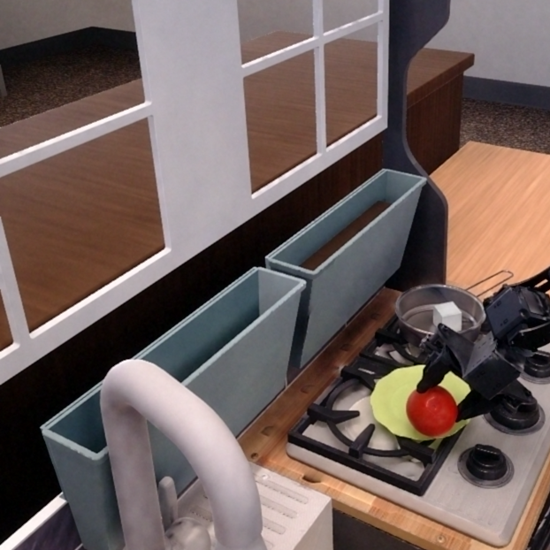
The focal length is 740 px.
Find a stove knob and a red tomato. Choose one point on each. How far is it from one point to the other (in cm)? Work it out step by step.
Stove knob: at (493, 461), depth ≈ 64.2 cm
Red tomato: at (431, 410), depth ≈ 63.2 cm
Gap in the image plane ≈ 7.2 cm
Depth gap = 64.2 − 63.2 = 1.0 cm
Straight-line distance = √(gap in the image plane² + depth gap²) = √(7.2² + 1.0²) = 7.3 cm
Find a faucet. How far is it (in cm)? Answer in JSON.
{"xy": [123, 397], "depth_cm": 41.4}
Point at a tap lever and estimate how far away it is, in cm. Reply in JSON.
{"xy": [194, 546], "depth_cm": 53.7}
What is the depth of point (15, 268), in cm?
71.4
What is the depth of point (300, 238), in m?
0.720
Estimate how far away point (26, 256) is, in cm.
73.4
